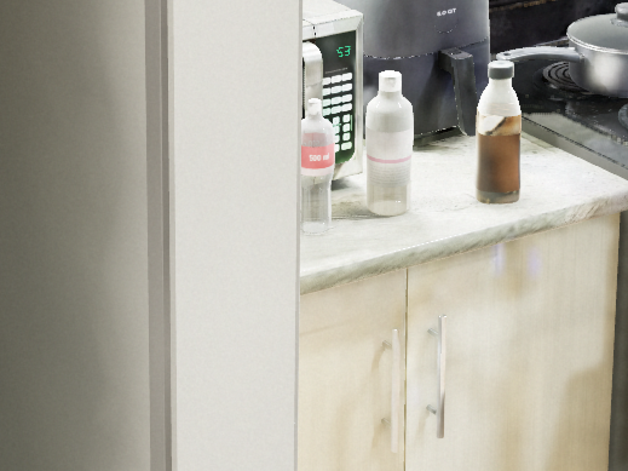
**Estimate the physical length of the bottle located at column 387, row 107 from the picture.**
0.22m

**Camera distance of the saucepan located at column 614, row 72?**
3.72m

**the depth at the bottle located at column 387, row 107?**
3.43m

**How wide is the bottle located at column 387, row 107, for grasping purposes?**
0.07m

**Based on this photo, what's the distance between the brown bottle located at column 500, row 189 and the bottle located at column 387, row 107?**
0.23m

